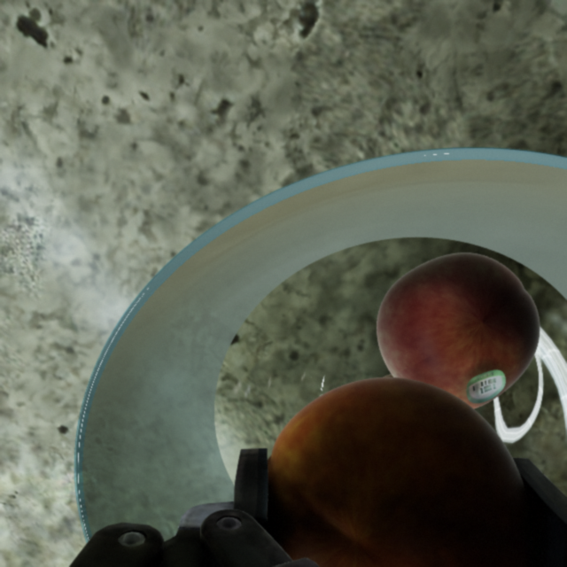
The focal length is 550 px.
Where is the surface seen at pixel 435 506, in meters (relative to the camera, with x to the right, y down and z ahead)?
(0.033, 0.049, 0.120)

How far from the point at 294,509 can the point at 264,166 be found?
18.9cm

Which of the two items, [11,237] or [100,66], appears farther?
[11,237]

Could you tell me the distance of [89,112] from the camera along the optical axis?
27.5 cm

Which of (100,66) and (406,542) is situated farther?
(100,66)

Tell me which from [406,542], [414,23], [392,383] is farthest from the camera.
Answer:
[414,23]

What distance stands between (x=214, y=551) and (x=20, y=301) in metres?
0.25

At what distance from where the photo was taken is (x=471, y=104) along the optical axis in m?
0.26

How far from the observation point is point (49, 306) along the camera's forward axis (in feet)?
1.02

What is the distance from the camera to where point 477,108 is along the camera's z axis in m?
0.26

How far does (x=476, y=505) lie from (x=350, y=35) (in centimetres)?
21.5

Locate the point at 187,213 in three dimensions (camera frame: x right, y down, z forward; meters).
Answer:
(-0.051, -0.037, 0.289)

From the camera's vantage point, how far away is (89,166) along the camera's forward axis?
284mm

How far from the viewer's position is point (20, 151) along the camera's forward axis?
0.28 meters

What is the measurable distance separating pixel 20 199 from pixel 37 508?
0.663 feet

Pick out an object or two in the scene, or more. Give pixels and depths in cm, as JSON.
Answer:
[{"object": "peach", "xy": [493, 341], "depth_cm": 21.6}]

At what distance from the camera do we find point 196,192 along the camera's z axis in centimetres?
28.5

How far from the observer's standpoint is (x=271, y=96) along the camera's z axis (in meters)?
0.27
